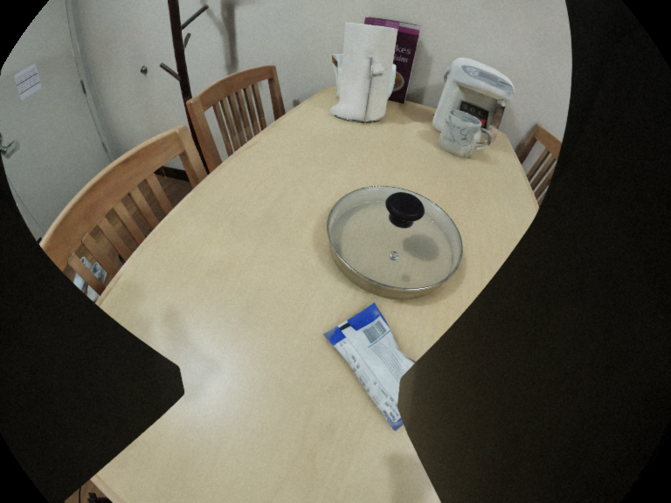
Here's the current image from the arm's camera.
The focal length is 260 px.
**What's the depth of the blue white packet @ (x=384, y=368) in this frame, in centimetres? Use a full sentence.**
The estimated depth of the blue white packet @ (x=384, y=368) from the camera is 25.5 cm.

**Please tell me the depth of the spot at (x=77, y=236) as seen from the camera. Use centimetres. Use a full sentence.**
The distance from the camera to the spot at (x=77, y=236) is 29.0 cm.

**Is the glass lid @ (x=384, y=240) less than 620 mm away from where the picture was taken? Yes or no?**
yes

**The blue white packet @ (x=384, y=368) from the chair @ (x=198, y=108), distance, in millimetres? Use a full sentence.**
Taking depth into account, the blue white packet @ (x=384, y=368) and the chair @ (x=198, y=108) are 747 mm apart.

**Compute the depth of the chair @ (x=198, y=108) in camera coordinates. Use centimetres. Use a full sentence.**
The chair @ (x=198, y=108) lies at roughly 58.2 cm from the camera.

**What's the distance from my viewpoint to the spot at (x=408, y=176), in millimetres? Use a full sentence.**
From where the picture was taken, the spot at (x=408, y=176) is about 522 mm away.

